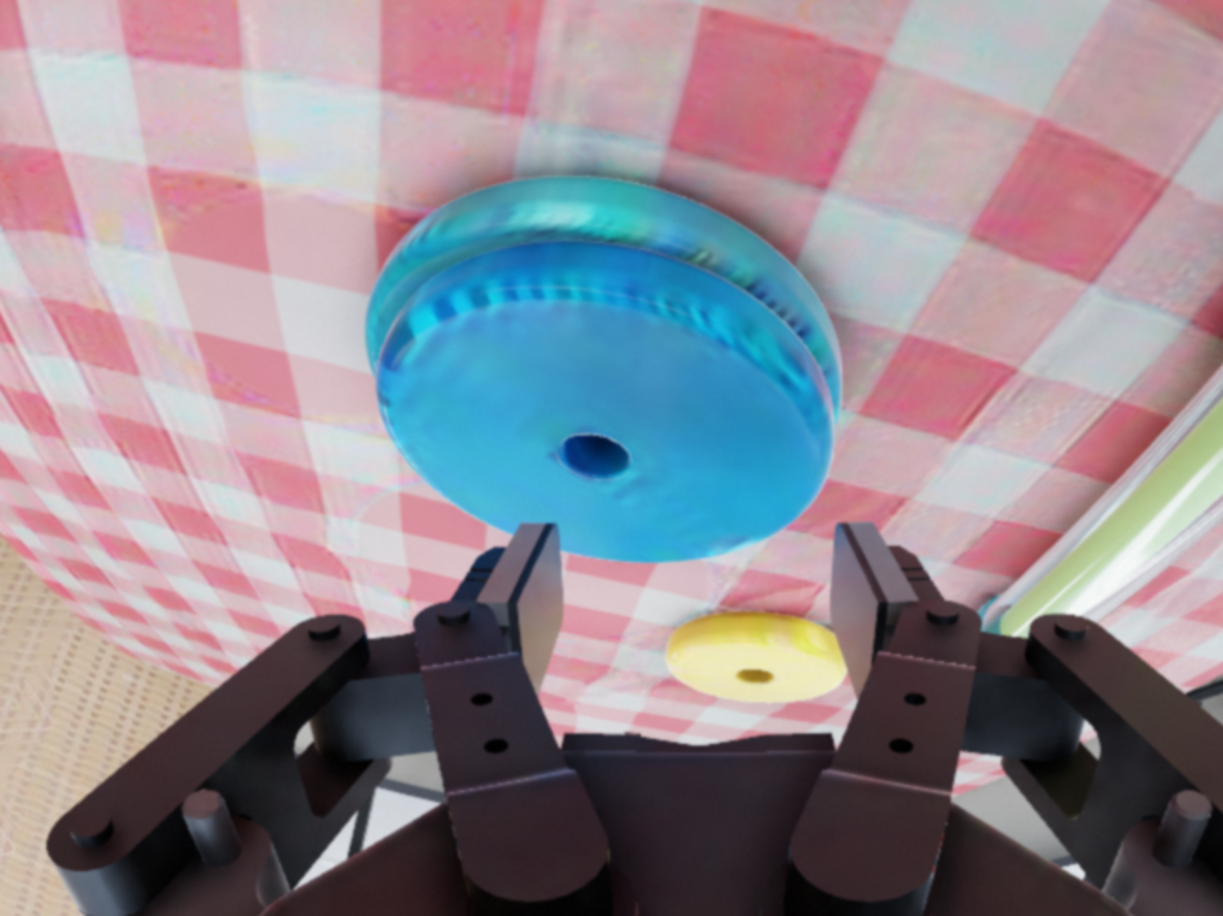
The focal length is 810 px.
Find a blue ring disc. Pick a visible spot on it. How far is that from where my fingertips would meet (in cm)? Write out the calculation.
Where the fingertips would meet: at (697, 575), depth ≈ 15.4 cm
Blue ring disc: at (605, 446), depth ≈ 19.5 cm
Ahead = object depth - fingertip depth = 19.5 - 15.4 = 4.1 cm
Right of the fingertips ≈ -2.1 cm
Down from the fingertips ≈ -2.6 cm
Straight-line distance = √(ahead² + right² + down²) = √(4.1² + (-2.1)² + (-2.6)²) = 5.3 cm
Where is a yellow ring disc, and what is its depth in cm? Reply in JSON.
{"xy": [738, 660], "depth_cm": 31.9}
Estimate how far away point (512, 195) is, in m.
0.149
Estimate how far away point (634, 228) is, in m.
0.145
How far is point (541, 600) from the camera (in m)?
0.138
